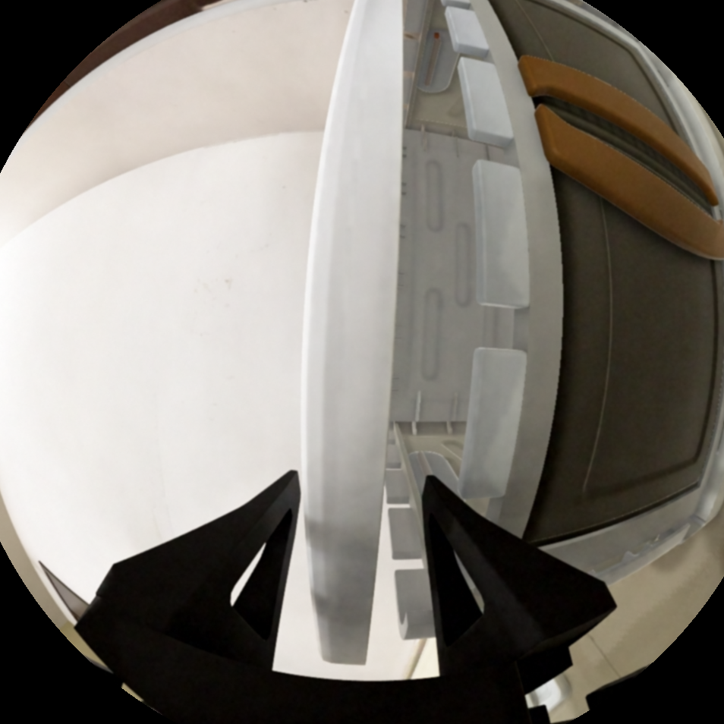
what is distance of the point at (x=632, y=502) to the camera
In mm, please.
About 91 mm
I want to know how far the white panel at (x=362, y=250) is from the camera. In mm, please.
About 59 mm
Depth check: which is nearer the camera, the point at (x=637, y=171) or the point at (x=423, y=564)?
The point at (x=637, y=171)
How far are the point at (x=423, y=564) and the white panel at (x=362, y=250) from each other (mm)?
About 183 mm
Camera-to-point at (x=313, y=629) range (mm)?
About 510 mm
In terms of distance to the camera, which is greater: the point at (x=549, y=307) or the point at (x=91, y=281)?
The point at (x=91, y=281)
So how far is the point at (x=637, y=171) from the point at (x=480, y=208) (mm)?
About 96 mm
